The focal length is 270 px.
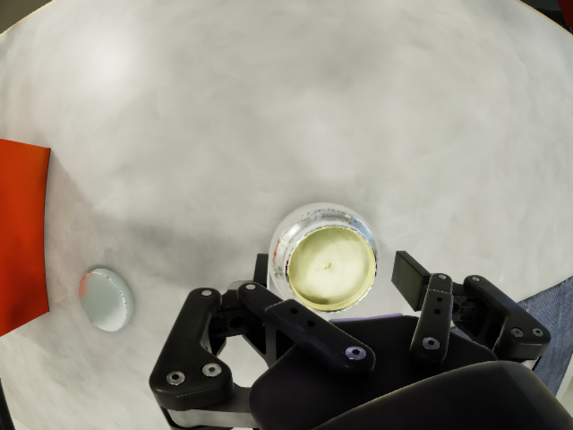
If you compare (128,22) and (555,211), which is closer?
(128,22)

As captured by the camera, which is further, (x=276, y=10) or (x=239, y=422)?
(x=276, y=10)

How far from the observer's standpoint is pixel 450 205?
0.223 meters

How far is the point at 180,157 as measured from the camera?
0.216 meters

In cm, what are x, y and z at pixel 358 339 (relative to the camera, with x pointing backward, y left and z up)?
(-8.2, -2.4, -4.2)

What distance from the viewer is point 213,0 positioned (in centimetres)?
20.4

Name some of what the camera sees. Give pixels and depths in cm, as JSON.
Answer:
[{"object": "silver glass container", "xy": [329, 266], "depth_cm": 17.3}, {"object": "silver lid", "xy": [110, 294], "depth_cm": 20.9}]

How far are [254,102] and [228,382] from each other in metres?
0.206

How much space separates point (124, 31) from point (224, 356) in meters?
0.350

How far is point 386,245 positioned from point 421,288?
102 millimetres

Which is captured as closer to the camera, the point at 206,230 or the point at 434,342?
the point at 434,342

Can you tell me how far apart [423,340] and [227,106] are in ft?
0.706

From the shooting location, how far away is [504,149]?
0.220 m

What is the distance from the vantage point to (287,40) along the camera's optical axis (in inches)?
8.26

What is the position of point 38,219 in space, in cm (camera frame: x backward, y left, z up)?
(-20.7, 26.9, -0.4)

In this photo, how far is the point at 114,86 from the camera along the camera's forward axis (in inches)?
8.23

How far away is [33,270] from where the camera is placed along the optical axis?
0.658 feet

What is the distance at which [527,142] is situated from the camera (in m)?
0.220
